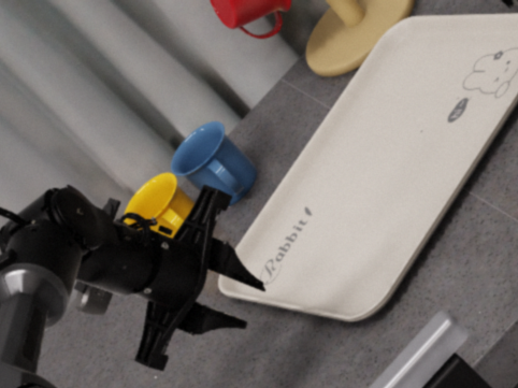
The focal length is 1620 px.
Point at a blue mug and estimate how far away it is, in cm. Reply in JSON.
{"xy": [205, 147], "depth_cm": 180.4}
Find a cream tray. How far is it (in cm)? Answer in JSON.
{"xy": [439, 85], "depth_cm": 167.2}
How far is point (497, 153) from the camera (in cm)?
154.2
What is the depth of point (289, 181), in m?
1.719
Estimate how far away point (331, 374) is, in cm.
149.6
